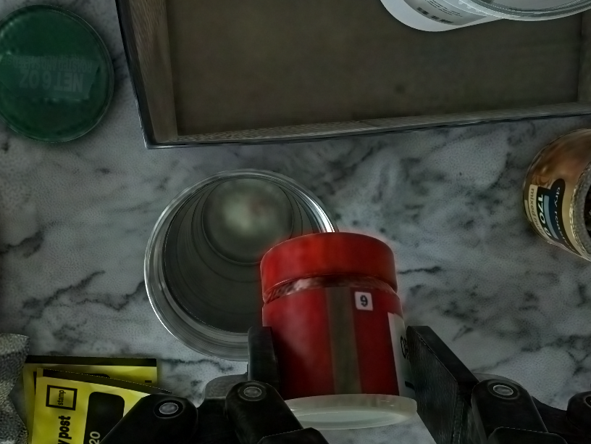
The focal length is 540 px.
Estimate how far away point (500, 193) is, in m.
0.371
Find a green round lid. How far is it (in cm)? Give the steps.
Pixel: (67, 87)
Opposite edges: (47, 5), (47, 142)
Size in the image = 142 − 5 = 137 px
Actual size ≈ 8.8 cm
Depth = focal length × actual size / size in the image = 540 × 8.8 / 137 = 34.7 cm
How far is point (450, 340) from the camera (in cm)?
39.5
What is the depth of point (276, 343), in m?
0.157
